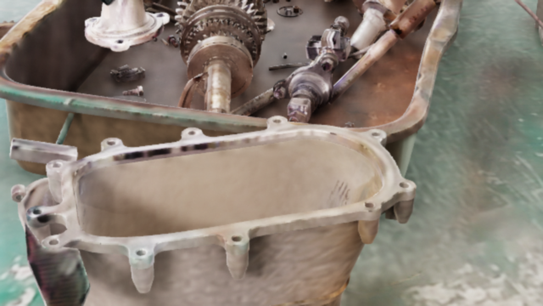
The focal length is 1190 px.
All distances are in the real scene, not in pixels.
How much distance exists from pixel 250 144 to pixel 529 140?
410 millimetres

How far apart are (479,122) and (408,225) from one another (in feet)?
0.71

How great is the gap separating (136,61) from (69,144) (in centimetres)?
26.7

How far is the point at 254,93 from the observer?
1.33 m

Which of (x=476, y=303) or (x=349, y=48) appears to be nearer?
(x=476, y=303)

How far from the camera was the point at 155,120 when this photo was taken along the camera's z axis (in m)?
1.08

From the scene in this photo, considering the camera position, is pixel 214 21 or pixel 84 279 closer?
pixel 84 279

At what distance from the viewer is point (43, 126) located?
45.22 inches

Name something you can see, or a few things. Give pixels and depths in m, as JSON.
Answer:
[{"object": "steel selector shaft", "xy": [327, 54], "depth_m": 1.258}, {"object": "small metal block", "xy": [125, 72], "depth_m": 1.347}, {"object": "bearing retainer flange", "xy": [135, 31], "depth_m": 1.189}, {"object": "metal gearbox case", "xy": [305, 218], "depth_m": 0.850}]

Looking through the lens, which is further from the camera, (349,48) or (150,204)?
(349,48)

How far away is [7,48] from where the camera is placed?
3.930 feet

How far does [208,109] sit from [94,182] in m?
0.29

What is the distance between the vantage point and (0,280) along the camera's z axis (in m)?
1.04

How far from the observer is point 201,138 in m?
0.95

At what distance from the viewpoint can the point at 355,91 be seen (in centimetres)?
133.2

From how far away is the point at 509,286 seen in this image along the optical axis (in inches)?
40.66

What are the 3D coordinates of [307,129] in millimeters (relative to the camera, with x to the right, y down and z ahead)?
(29, -19, 959)

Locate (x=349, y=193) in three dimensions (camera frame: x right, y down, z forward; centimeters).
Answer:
(6.2, 3.2, 95.4)
